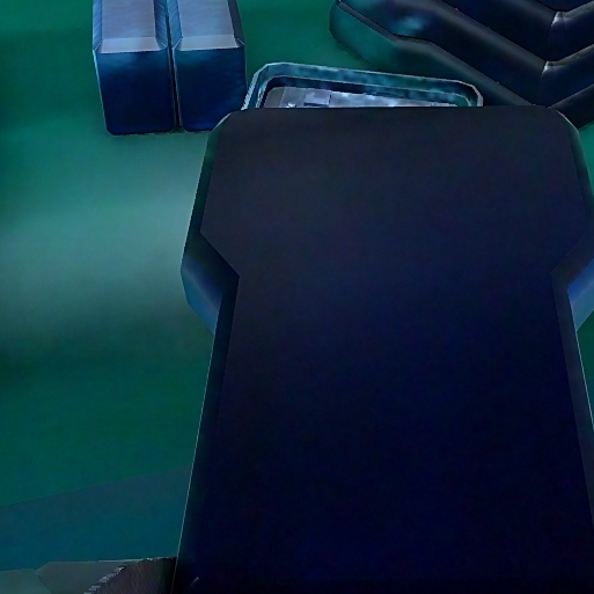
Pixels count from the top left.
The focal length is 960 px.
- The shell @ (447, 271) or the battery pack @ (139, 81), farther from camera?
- the battery pack
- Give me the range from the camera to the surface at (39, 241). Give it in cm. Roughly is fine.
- 40cm
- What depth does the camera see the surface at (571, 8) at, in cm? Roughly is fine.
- 38cm
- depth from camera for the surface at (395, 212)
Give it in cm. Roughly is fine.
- 22cm
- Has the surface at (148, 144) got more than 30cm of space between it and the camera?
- yes
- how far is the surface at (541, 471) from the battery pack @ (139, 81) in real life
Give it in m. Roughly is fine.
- 0.30m
